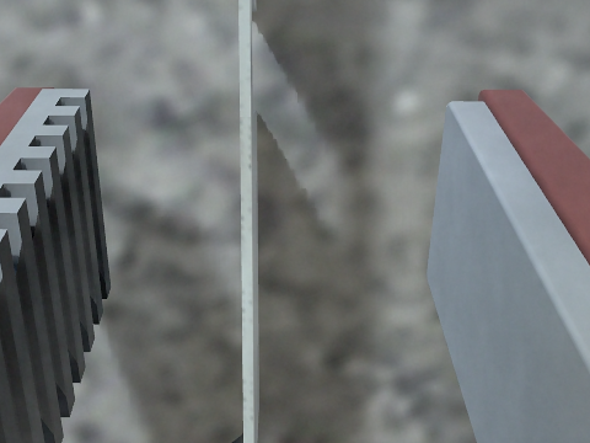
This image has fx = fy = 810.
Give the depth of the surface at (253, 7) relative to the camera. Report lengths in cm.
7.8
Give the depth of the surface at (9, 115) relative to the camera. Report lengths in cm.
6.3
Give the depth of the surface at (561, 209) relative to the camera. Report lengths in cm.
5.1
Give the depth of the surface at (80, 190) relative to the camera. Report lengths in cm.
6.5
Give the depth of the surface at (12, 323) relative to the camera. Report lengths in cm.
4.8
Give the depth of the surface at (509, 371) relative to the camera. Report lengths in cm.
5.1
